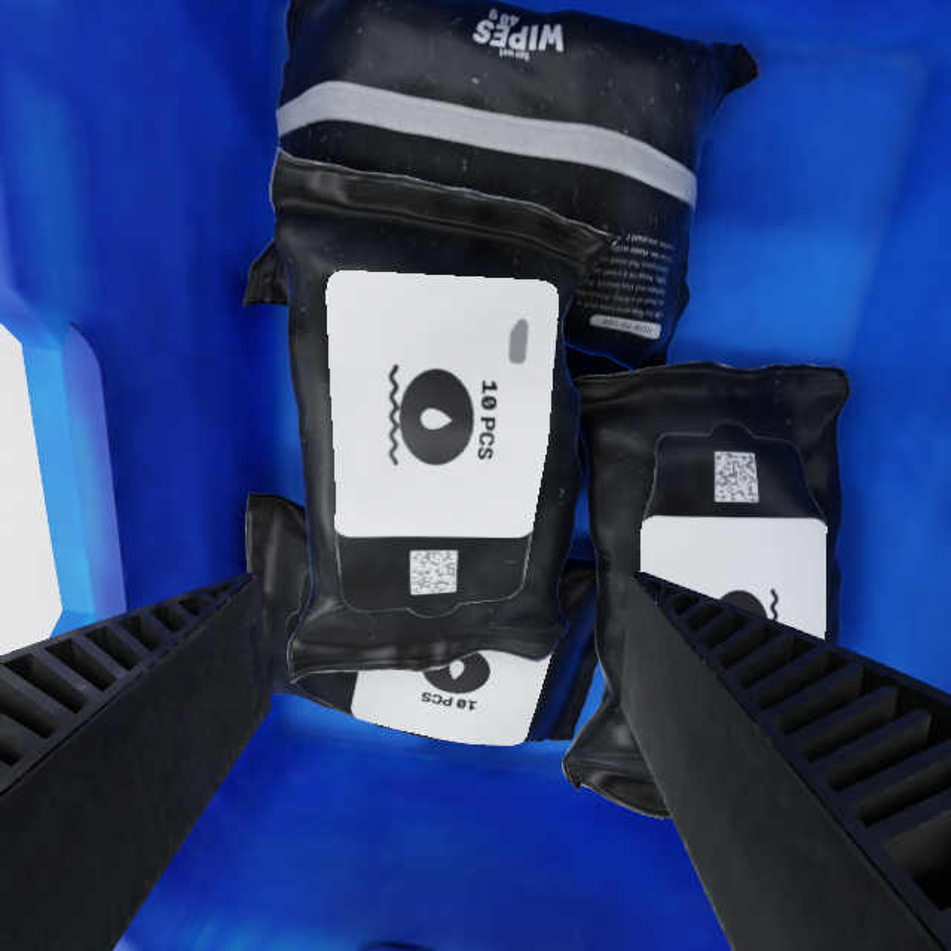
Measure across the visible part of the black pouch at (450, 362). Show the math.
Actual size ≈ 13.2 cm
Edges: (443, 185), (462, 658)
Size in the image = √((462 - 443)² + (658 - 185)²) = 473 px
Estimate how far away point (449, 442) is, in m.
0.12
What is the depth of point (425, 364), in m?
0.12
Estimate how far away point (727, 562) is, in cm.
13.9
